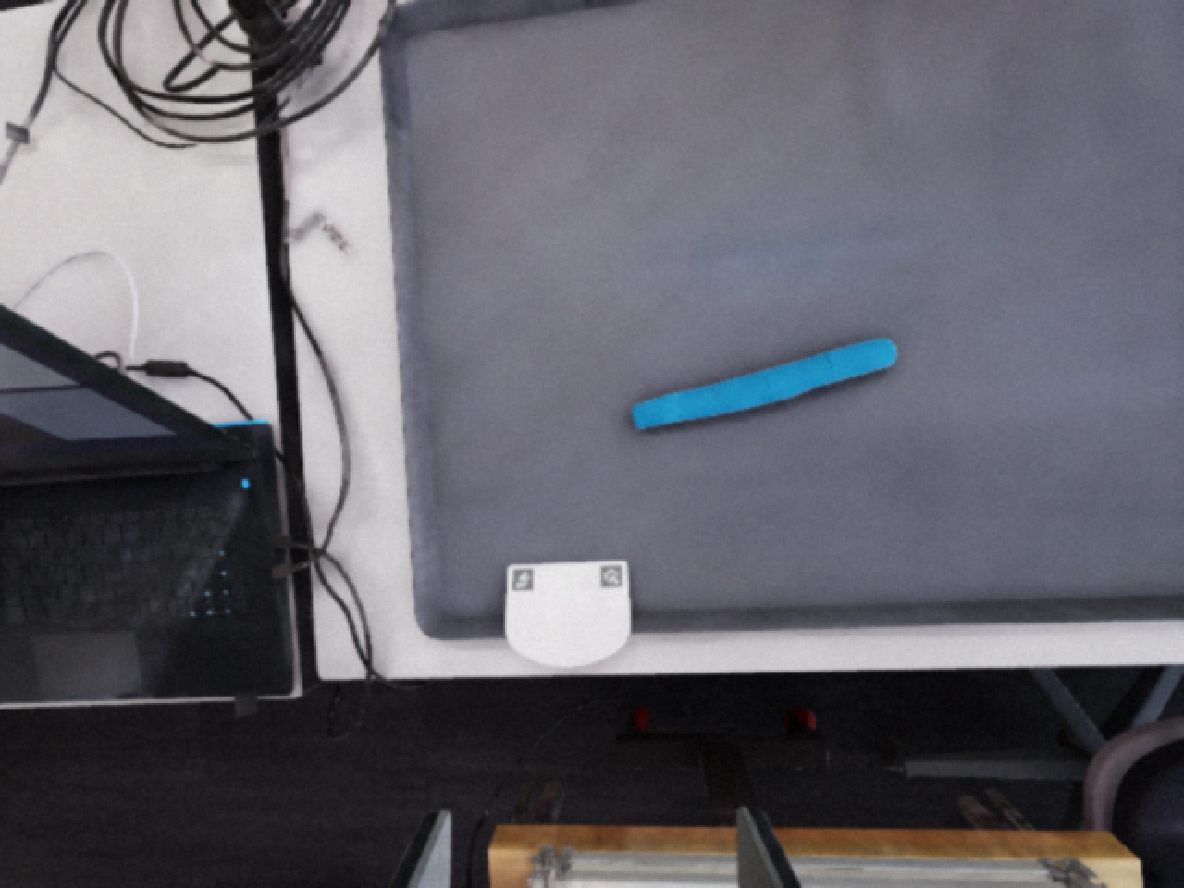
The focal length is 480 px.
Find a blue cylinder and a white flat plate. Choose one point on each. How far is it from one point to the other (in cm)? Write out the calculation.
Blue cylinder: at (846, 365), depth ≈ 42.9 cm
White flat plate: at (557, 631), depth ≈ 45.5 cm
Difference in the image plane ≈ 35.7 cm
Depth difference = 45.5 − 42.9 = 2.6 cm
Straight-line distance = √(difference in the image plane² + depth difference²) = √(35.7² + 2.6²) = 35.8 cm
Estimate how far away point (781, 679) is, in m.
1.13
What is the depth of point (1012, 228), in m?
0.43
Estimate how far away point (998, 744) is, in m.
1.08
